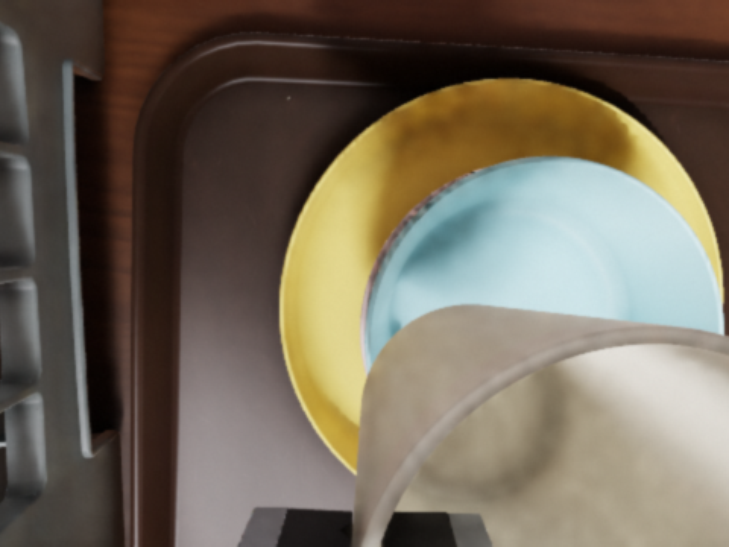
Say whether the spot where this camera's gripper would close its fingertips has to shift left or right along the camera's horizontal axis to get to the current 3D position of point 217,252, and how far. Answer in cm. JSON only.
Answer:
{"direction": "left", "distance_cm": 6.4}

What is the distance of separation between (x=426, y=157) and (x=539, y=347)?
18.0 cm

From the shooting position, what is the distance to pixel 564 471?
0.145 meters

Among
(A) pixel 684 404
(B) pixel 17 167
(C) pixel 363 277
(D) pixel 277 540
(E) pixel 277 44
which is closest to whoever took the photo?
(D) pixel 277 540

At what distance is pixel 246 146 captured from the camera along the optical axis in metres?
0.238

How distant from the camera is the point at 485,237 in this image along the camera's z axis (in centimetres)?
22.3

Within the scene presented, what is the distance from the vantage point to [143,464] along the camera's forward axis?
233 millimetres

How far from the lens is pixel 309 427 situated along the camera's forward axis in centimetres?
25.0

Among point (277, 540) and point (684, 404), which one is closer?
point (277, 540)

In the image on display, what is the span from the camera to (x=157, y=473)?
24.0 cm

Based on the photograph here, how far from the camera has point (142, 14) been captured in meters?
0.235

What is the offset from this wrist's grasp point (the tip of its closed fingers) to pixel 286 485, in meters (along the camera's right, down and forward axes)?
(-0.036, 0.054, 0.166)

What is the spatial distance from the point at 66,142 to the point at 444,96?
0.144 metres

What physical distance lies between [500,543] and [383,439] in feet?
0.245

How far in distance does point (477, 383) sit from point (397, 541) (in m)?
0.025

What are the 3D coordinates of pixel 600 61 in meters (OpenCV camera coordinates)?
(0.098, -0.087, 0.228)

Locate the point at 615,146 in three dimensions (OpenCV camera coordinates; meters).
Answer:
(0.108, -0.054, 0.237)

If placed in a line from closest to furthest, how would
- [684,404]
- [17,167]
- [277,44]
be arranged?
[684,404]
[17,167]
[277,44]

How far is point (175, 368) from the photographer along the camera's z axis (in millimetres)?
244

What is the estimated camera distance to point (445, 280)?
0.734ft

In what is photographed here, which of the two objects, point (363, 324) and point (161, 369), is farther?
point (161, 369)

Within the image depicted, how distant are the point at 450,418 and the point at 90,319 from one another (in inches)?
8.74

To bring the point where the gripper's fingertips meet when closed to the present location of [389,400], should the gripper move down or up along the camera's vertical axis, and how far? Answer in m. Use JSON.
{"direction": "up", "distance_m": 0.021}

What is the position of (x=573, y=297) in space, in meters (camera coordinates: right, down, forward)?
(0.086, 0.010, 0.226)

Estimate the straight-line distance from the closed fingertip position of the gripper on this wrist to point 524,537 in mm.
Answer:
68

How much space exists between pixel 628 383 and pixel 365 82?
16.8cm

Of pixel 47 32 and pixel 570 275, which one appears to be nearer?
pixel 47 32
